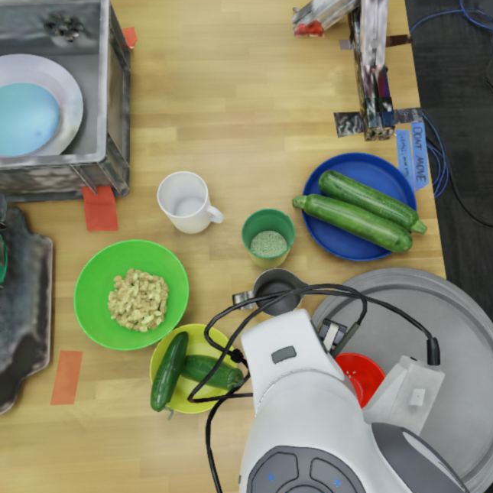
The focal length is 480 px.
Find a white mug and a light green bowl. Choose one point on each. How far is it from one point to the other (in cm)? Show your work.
White mug: at (183, 195), depth ~ 76.9 cm
Light green bowl: at (121, 259), depth ~ 71.5 cm
Gap across the image ~ 13.1 cm
Depth gap = 76.9 - 71.5 = 5.4 cm
Distance = sqrt(gap across the image**2 + depth gap**2) = sqrt(13.1**2 + 5.4**2) = 14.2 cm
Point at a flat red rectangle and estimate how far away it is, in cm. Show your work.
Position in the image: (103, 204)
Opposite edges: (97, 186), (102, 230)
Apparent size = sqrt((102 - 97)**2 + (230 - 186)**2) = 44 px
Actual size ~ 7.0 cm
Depth = focal length * actual size / apparent size = 480 * 7.0 / 44 = 76.4 cm
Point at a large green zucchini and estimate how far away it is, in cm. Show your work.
Position in the image: (343, 211)
Opposite edges: (299, 195), (411, 245)
Apparent size = sqrt((411 - 299)**2 + (245 - 195)**2) = 123 px
Actual size ~ 18.9 cm
Depth = focal length * actual size / apparent size = 480 * 18.9 / 123 = 73.8 cm
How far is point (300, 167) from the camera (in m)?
0.81
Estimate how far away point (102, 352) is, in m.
0.71
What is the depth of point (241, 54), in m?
0.87
